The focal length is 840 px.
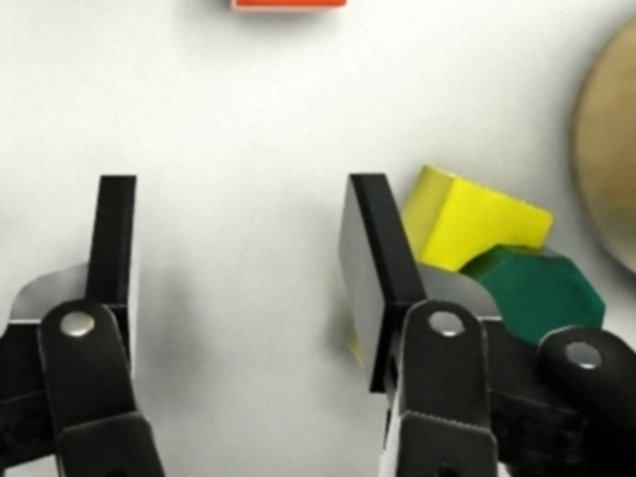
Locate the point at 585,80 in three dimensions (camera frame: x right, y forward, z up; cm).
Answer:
(7.7, 26.0, 4.7)

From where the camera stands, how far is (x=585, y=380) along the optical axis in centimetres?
12.8

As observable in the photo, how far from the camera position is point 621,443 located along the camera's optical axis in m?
0.124

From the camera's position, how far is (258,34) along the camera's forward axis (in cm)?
24.8

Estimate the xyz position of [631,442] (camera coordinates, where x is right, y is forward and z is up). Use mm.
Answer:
(40, 122, -26)

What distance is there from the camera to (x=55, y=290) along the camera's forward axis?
138 mm

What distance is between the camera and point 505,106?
0.866ft

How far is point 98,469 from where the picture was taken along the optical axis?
10.2 cm

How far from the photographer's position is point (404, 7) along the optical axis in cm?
25.3

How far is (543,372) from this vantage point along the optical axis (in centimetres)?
13.1

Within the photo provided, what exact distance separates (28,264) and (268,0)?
0.110 m

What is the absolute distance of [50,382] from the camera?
0.381ft

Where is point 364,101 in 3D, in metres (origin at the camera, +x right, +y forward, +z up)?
(0.013, 0.257, 0.042)
